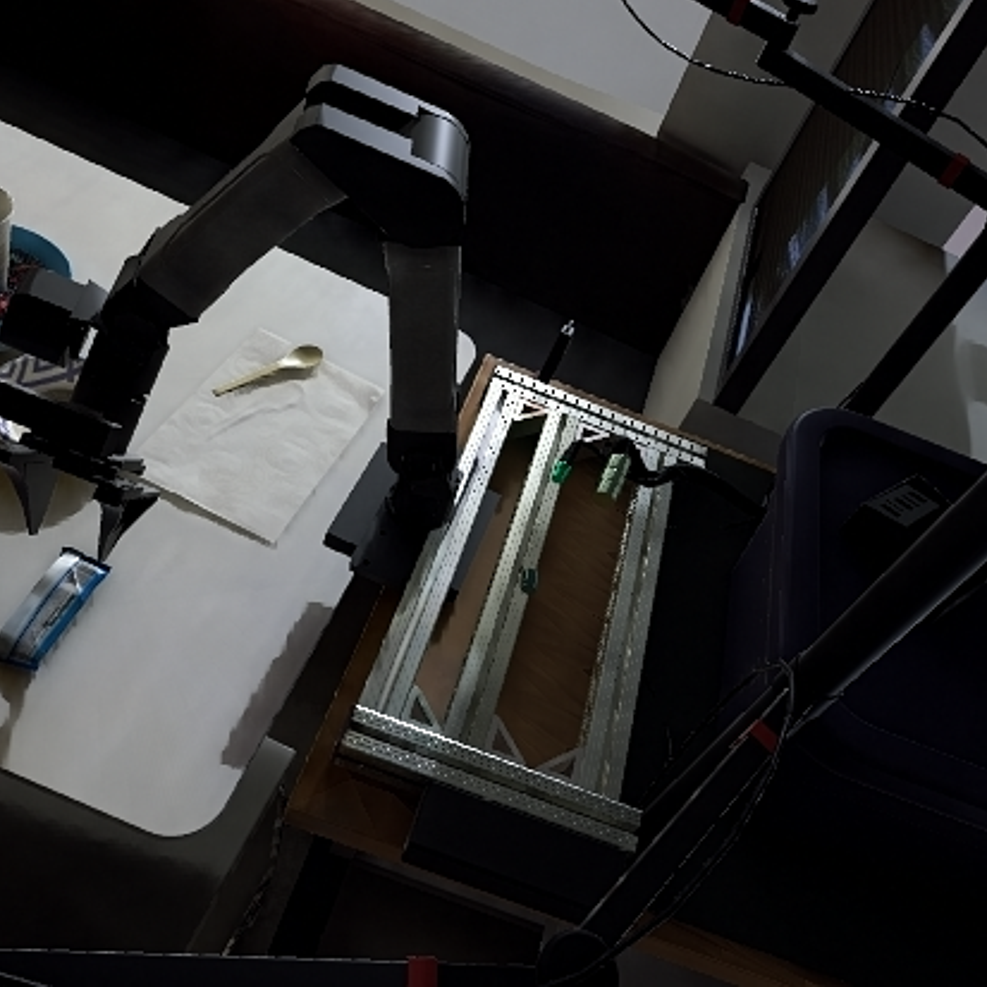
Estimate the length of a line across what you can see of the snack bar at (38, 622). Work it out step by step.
True size ≈ 11.9 cm
Opposite edges: (8, 664), (86, 557)
Size in the image = √((86 - 8)² + (664 - 557)²) = 132 px
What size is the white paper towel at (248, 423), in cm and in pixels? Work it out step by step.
True size ≈ 18.1 cm
Opposite edges: (200, 387), (322, 477)
Size in the image = √((322 - 200)² + (477 - 387)²) = 152 px
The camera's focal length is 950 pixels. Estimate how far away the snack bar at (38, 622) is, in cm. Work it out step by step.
Depth = focal length · true size / size in the image = 950 · 11.9 / 132 = 85.6 cm
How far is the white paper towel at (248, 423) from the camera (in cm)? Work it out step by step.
Depth = focal length · true size / size in the image = 950 · 18.1 / 152 = 113.1 cm
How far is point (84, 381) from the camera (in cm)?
78.5
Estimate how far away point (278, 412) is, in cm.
111.1
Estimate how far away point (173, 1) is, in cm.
167.1
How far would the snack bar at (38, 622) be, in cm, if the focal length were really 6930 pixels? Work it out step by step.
Depth = focal length · true size / size in the image = 6930 · 11.9 / 132 = 624.8 cm
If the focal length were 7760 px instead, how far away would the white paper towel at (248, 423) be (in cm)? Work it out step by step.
Depth = focal length · true size / size in the image = 7760 · 18.1 / 152 = 924.1 cm
